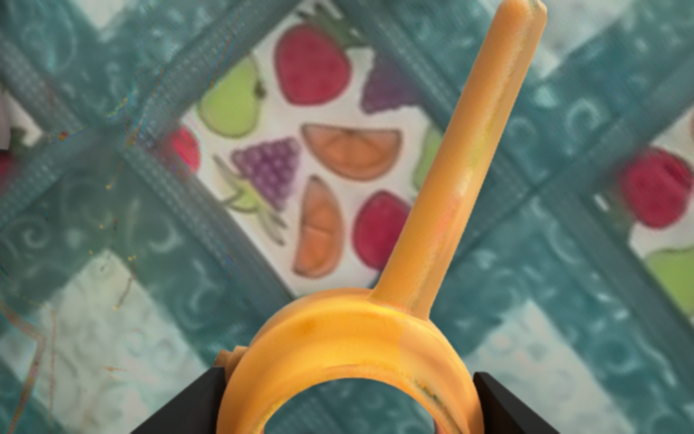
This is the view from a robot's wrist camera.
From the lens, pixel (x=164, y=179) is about 0.16 meters away.
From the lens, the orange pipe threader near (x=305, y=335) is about 0.09 meters away.
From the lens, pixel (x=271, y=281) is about 0.16 meters away.
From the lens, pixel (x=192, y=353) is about 0.16 meters away.
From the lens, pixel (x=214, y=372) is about 0.10 meters away.
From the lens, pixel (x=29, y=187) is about 0.16 meters away.
